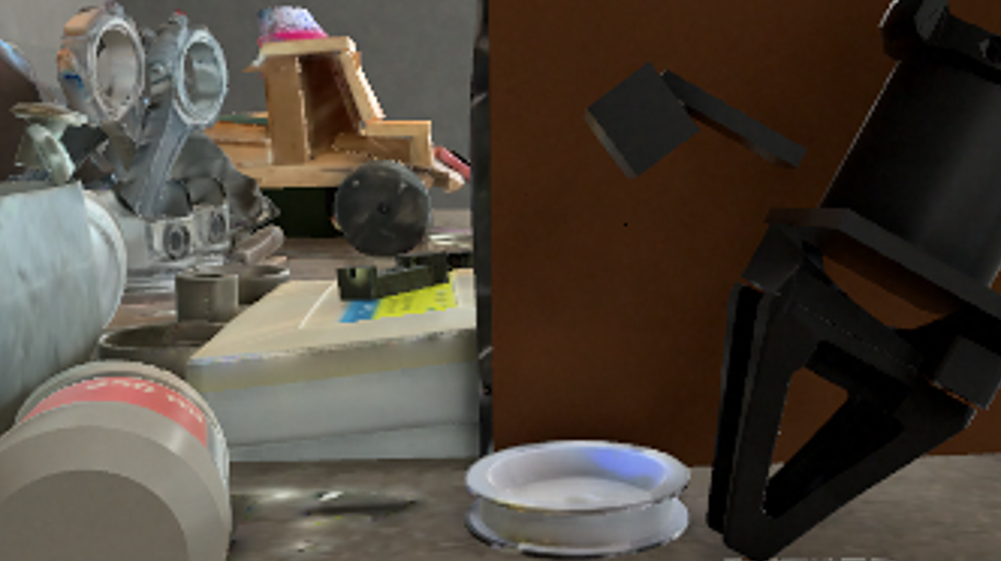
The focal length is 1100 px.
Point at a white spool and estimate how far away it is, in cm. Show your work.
Pixel: (571, 478)
Opposite edges: (473, 500), (681, 500)
Size in the image = 681 − 473 = 208 px
Physical size ≈ 7.4 cm
Depth = focal length × physical size ÷ size in the image = 1100 × 7.4 ÷ 208 = 39.1 cm
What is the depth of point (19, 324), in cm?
44.0
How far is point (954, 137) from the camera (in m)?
0.310
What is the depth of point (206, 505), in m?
0.263
